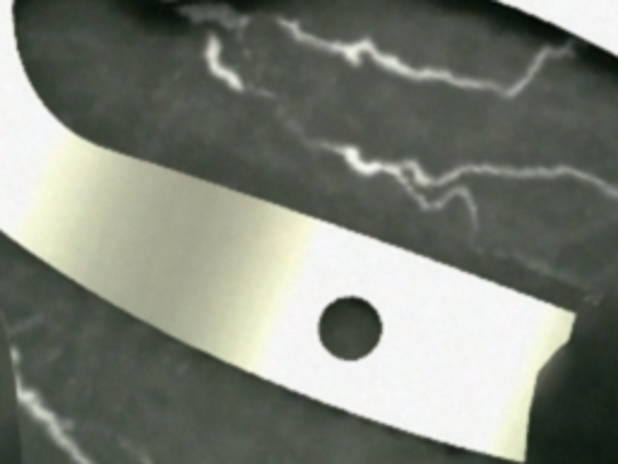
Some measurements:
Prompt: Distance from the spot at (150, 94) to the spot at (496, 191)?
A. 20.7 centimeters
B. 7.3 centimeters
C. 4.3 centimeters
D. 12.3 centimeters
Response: C

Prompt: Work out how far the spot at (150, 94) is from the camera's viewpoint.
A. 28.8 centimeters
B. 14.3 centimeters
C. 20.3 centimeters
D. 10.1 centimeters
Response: C

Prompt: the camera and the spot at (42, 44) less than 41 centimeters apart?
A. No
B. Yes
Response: B

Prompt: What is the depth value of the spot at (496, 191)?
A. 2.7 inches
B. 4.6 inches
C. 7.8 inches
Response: C

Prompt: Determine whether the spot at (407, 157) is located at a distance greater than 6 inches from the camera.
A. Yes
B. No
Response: A

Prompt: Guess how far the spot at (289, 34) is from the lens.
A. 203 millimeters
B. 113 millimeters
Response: A

